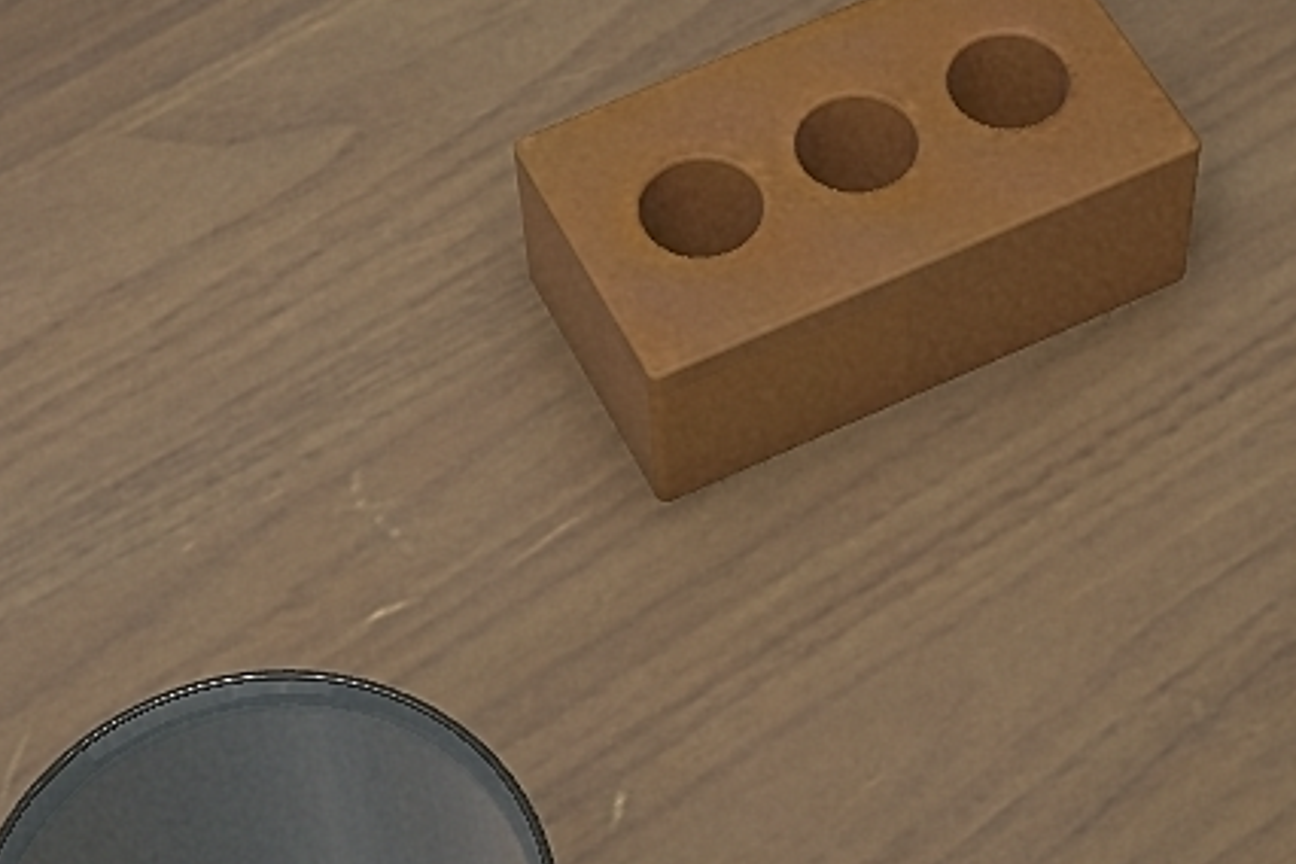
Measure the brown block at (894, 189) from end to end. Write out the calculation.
Real size ≈ 10.8 cm
Endpoints: (561, 334), (1155, 76)
Size in the image = √((1155 − 561)² + (334 − 76)²) = 648 px
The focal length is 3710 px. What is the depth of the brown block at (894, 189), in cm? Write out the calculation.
Distance = focal length × real size ÷ size in the image = 3710 × 10.8 ÷ 648 = 61.8 cm
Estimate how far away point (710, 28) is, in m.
0.68
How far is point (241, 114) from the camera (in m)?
0.67
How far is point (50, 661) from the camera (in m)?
0.60
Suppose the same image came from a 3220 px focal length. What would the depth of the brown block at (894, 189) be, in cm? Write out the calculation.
Distance = focal length × real size ÷ size in the image = 3220 × 10.8 ÷ 648 = 53.7 cm
